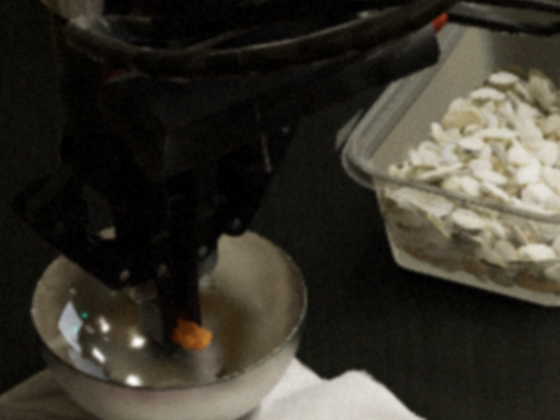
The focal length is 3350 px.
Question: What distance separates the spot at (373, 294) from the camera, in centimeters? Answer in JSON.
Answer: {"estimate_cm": 159}

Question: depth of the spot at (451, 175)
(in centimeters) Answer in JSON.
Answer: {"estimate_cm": 162}

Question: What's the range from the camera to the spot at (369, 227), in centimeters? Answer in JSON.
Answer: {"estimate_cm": 164}

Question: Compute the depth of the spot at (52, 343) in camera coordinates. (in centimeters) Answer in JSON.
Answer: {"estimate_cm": 151}

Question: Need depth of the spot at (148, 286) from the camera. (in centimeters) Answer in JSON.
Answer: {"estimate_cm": 142}

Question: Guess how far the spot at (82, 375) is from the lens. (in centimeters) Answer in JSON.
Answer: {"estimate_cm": 146}

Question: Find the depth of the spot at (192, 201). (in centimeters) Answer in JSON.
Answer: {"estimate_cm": 140}

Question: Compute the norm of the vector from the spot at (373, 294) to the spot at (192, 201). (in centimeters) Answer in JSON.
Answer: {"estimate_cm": 21}

